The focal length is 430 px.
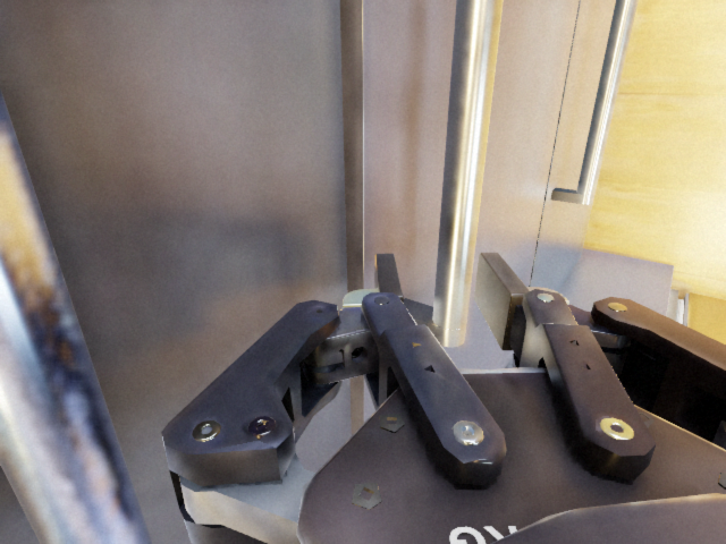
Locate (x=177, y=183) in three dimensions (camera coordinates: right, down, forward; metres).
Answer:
(-0.048, -0.023, 0.111)

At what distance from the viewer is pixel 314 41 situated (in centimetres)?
13.9

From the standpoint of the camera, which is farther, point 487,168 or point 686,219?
point 686,219

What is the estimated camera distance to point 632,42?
0.645 meters

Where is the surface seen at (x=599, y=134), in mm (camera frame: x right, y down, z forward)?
(219, -128, 398)

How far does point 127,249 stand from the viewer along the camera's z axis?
10.5 cm

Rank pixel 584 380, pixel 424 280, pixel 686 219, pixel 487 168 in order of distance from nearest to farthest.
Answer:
pixel 584 380, pixel 424 280, pixel 487 168, pixel 686 219

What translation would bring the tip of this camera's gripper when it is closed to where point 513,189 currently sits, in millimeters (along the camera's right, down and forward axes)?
(87, -65, 158)

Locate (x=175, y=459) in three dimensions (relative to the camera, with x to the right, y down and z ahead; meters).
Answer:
(-0.034, 0.034, 0.077)

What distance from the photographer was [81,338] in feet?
0.226

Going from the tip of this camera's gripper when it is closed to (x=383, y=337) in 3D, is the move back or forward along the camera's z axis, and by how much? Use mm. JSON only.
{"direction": "back", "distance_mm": 70}

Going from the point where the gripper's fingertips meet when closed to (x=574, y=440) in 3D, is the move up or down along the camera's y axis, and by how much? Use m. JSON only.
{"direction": "down", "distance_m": 0.029}

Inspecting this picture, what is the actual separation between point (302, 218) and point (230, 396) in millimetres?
80

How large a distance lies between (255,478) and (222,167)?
0.271 feet

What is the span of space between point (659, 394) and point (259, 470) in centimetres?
10.1

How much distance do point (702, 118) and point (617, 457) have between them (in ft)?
2.507

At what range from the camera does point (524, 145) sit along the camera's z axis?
326mm

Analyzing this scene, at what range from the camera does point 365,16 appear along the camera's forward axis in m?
0.145

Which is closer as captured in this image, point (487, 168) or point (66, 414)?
point (66, 414)

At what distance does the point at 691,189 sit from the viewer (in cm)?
66.3

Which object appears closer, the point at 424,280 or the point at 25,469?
the point at 25,469

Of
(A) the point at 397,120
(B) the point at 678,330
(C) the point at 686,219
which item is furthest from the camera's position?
(C) the point at 686,219

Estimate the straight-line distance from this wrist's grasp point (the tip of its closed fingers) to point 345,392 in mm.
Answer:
77

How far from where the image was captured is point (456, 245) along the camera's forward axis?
17.7 centimetres

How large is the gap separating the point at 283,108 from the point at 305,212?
3.6 cm

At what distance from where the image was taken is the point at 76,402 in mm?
68

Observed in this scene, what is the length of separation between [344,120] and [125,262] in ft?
0.310
